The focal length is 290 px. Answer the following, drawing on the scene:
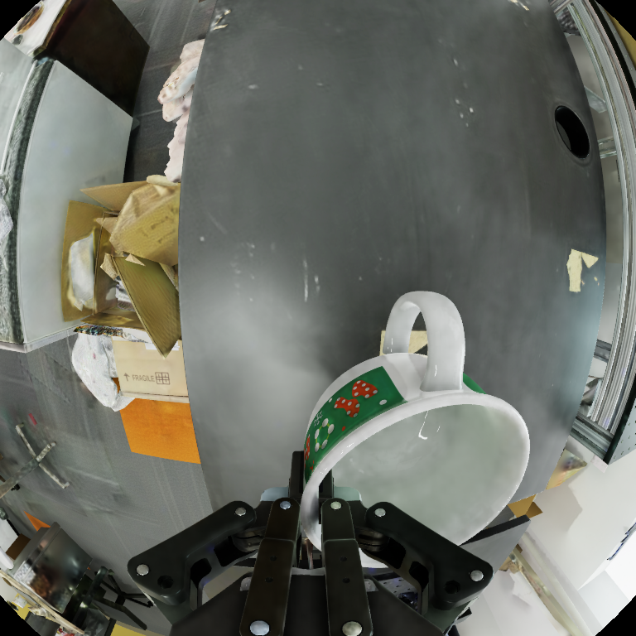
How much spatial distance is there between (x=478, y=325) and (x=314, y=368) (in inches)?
6.29

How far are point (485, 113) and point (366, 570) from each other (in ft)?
2.003

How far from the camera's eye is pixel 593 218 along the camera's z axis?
23.0 cm

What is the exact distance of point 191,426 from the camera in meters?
1.070

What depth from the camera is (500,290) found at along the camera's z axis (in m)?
0.242

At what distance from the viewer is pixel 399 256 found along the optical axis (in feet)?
0.762

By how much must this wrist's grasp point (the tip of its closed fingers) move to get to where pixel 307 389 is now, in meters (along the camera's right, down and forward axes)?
(-0.006, -0.019, 0.103)

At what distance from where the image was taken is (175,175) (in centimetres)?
26.1

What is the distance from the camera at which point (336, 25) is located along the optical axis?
7.19 inches

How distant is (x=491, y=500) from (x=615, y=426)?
0.972 feet

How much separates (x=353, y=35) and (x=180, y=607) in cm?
40.2

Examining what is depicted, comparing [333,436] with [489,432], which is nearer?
[333,436]

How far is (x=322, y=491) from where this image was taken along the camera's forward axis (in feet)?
0.373

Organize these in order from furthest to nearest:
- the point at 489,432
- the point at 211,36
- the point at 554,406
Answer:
the point at 554,406 > the point at 211,36 > the point at 489,432

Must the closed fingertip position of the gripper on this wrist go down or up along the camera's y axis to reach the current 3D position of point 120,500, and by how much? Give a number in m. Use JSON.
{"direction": "down", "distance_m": 0.966}

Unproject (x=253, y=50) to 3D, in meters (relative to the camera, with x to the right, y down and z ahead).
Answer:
(-0.060, -0.251, 0.187)

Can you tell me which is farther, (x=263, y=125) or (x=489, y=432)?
(x=263, y=125)

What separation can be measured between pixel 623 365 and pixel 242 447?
46.6 cm

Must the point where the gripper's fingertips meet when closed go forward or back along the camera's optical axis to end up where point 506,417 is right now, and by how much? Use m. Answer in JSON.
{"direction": "back", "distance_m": 0.042}

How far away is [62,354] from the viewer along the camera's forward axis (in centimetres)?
98.6

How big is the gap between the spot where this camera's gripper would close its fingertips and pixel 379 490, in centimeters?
7.3

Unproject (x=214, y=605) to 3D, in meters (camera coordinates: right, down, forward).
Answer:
(-0.032, 0.090, 0.054)

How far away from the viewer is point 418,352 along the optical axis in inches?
9.82

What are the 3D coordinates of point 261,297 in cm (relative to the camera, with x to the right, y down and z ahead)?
(-4.6, -1.7, 23.4)

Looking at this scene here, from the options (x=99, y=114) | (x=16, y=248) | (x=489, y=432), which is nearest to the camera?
(x=489, y=432)

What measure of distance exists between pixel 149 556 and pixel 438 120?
34.6 cm

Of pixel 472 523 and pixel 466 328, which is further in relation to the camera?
pixel 466 328
